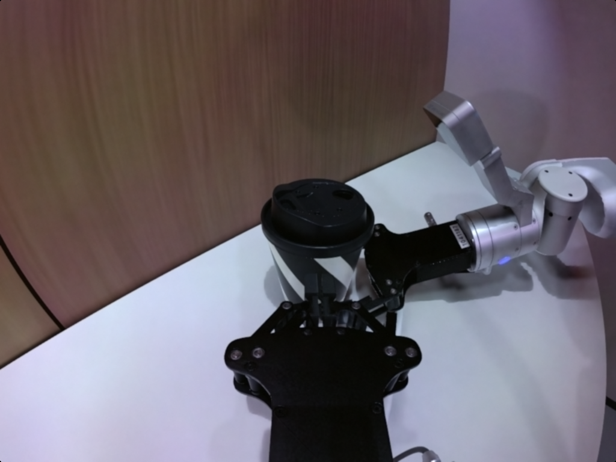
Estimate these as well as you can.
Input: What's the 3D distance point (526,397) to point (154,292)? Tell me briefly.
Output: Somewhere around 15 inches.
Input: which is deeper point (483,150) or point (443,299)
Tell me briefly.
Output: point (443,299)
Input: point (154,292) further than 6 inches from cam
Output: yes
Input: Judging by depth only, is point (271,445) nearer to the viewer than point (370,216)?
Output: yes
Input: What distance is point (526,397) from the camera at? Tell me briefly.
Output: 6 inches.
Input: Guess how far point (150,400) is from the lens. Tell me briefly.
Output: Approximately 6 inches.
